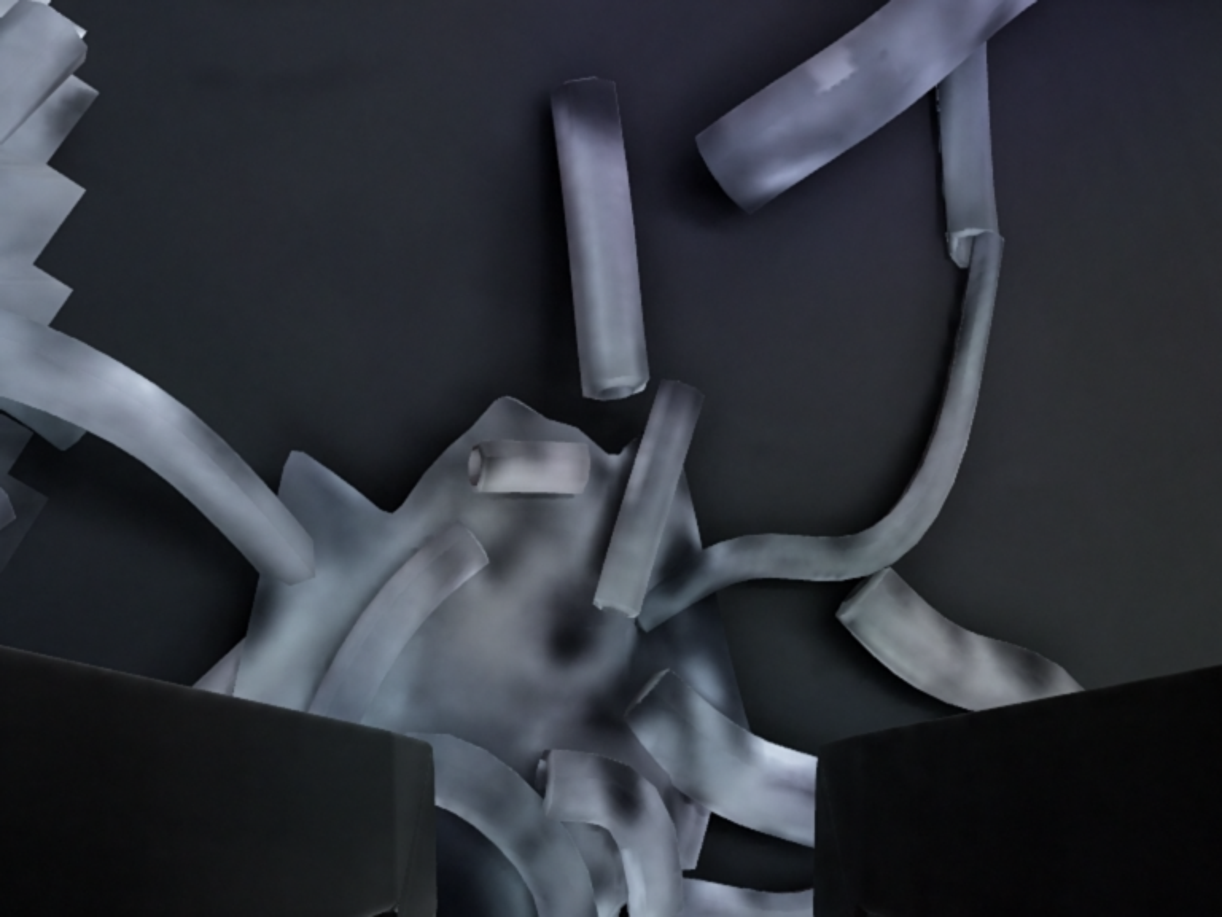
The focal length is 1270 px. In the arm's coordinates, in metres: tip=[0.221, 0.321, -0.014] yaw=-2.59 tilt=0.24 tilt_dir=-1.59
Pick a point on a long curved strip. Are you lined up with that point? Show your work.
Long curved strip: at (793, 131)
Spot straight below the gripper: (546, 726)
Error right in the picture: about 0.031 m
Error up in the picture: about 0.075 m
Picture right, in the arm's axes = (cos(yaw), sin(yaw)) = (cos(-2.59), sin(-2.59)) = (-0.852, -0.524)
Picture up, in the arm's axes = (-sin(yaw), cos(yaw)) = (0.524, -0.852)
Move = error right * picture right + error up * picture up = 0.031 * (-0.852, -0.524) + 0.075 * (0.524, -0.852) = (0.013, -0.080) m
New position = tip + move = (0.221, 0.321) + (0.013, -0.080) = (0.234, 0.241) m
Length of the move = sqrt(0.013^2 + (-0.080)^2) = 0.081 m
Lined up (within 0.02 m)? 0.081 >= 0.02, so no
